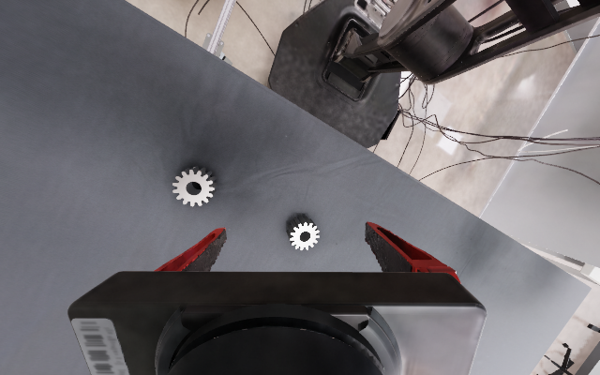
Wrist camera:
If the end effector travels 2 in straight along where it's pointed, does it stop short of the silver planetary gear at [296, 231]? yes
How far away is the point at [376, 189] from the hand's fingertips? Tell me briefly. roughly 8.2 in
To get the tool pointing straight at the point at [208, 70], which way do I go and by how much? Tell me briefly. It needs 3.8 in left and 5.2 in up.
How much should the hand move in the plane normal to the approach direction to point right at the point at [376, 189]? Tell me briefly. The gripper should go 4.8 in right and 0.7 in down.
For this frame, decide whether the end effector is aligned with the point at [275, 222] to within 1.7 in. no
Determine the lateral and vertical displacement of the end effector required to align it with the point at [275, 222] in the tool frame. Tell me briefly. Shift 1.3 in left and 2.2 in down.
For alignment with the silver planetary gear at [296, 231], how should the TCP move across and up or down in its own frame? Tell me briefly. Move 0.1 in left and 2.3 in down.
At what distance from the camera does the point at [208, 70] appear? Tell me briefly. Around 8.4 in.
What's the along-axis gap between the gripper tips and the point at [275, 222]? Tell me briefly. It's 4.9 in.
